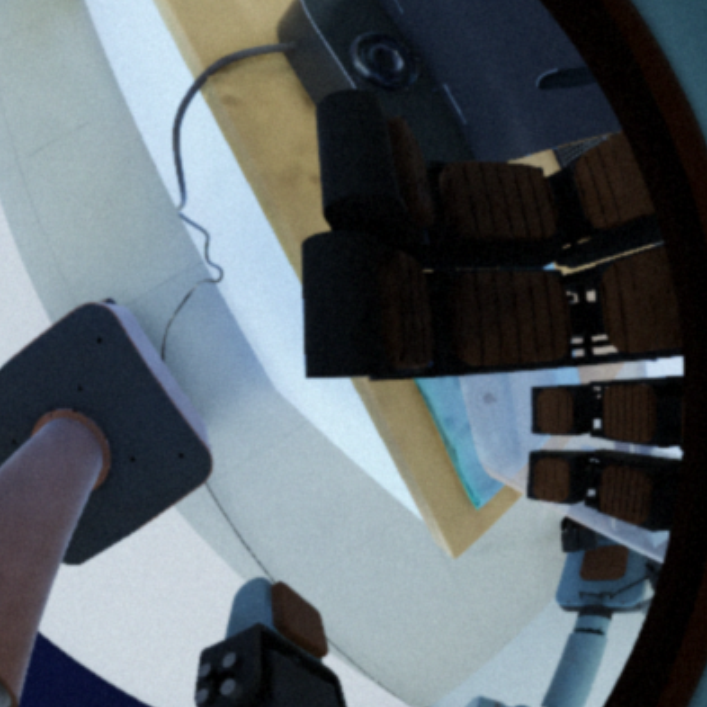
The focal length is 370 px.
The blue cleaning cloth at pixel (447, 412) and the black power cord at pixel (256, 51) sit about 29.5 cm from each other.
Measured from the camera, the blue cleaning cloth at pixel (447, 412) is 28.2 cm away.
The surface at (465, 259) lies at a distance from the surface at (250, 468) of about 110.4 cm.
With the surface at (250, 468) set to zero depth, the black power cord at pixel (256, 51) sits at -88.7 cm.
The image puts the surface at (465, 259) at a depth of 7.5 cm.
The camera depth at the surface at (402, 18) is 17.1 cm.
